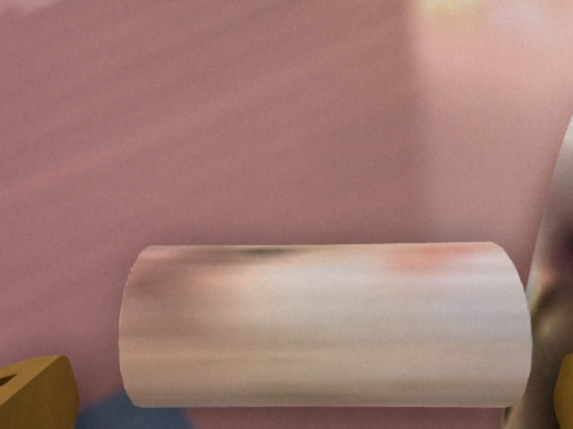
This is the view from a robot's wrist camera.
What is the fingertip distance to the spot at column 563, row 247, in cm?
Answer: 6.4 cm
